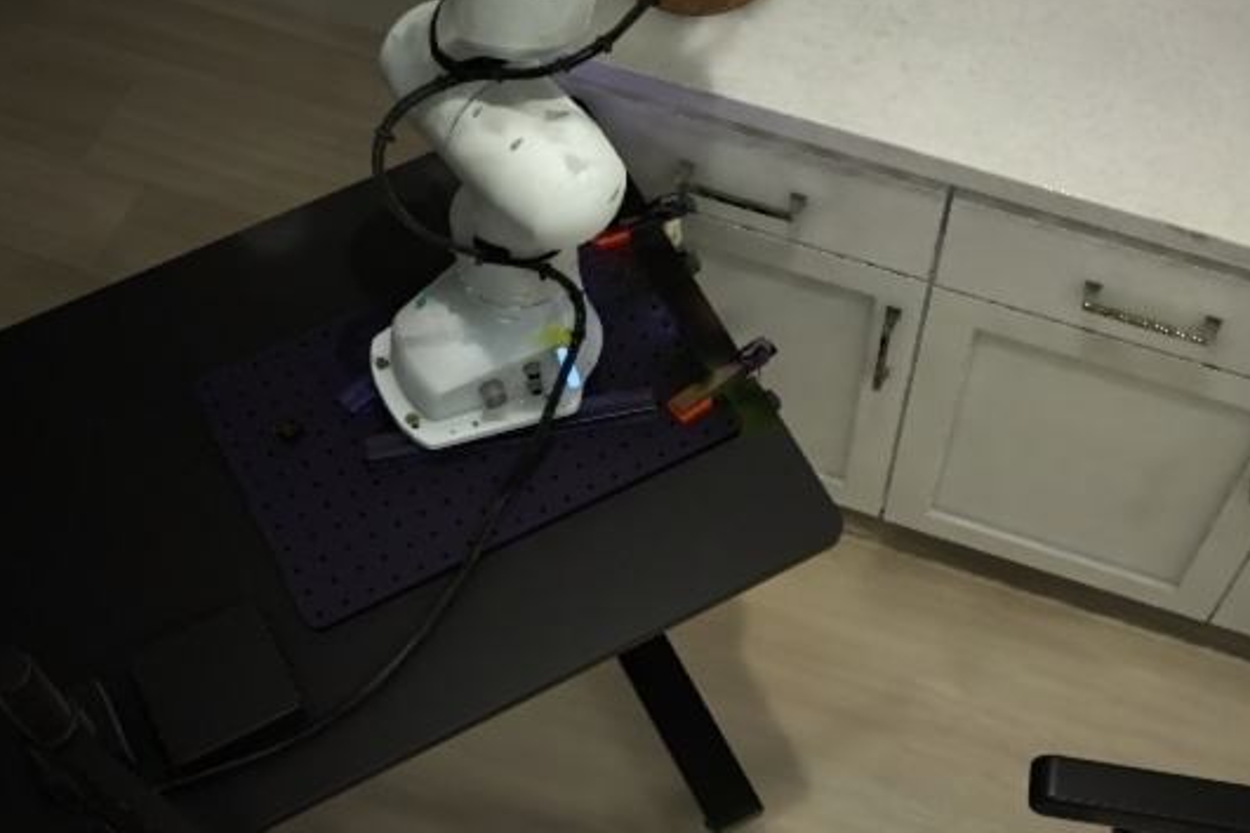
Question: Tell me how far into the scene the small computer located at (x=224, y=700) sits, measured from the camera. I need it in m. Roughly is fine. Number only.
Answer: 1.6

